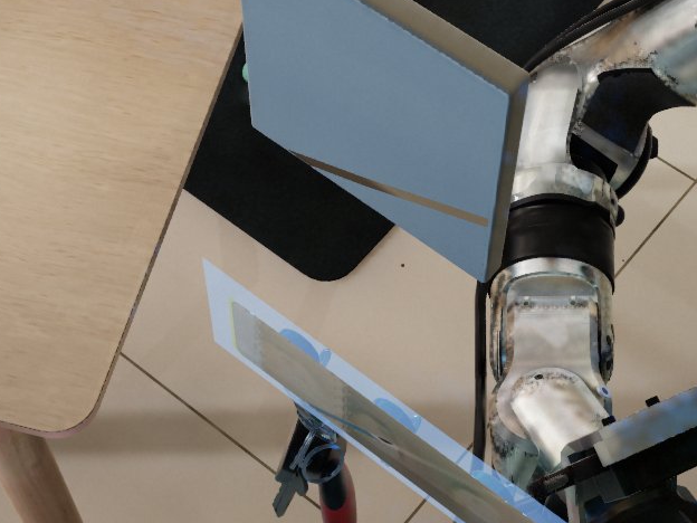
the spot at (130, 47) camera depth: 105.1 cm
which farther the spot at (27, 474) vs the spot at (633, 277): the spot at (633, 277)
the spot at (114, 253) distance to camera: 96.9 cm
measured depth of the spot at (411, 384): 177.2 cm
